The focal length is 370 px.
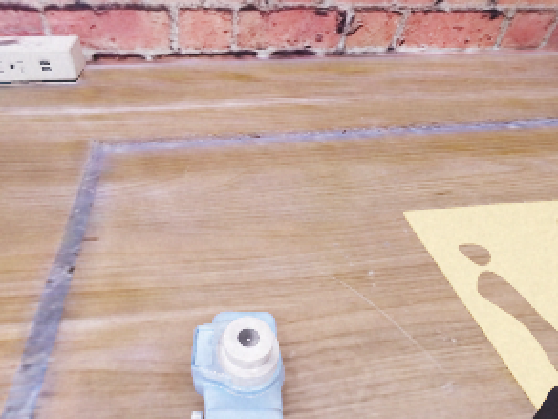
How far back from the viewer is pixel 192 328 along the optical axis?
252mm

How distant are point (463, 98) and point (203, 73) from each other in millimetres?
397

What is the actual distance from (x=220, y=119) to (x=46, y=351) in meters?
0.349

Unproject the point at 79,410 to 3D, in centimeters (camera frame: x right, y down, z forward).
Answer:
(-12.2, 12.1, 20.0)

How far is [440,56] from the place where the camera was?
2.422ft

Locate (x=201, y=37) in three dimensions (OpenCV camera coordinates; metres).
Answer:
(-0.140, -0.283, 0.641)

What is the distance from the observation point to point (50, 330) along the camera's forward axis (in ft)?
0.779

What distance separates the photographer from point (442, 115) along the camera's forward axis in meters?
0.547

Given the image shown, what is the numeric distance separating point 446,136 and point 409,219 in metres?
0.185

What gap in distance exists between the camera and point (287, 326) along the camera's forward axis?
0.262 metres

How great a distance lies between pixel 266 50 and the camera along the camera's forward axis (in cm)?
67.9

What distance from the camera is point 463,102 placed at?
586 millimetres

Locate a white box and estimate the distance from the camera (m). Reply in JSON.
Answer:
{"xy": [31, 50], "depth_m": 0.515}

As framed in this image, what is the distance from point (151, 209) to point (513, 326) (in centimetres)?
31.0

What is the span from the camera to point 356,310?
27.8 centimetres
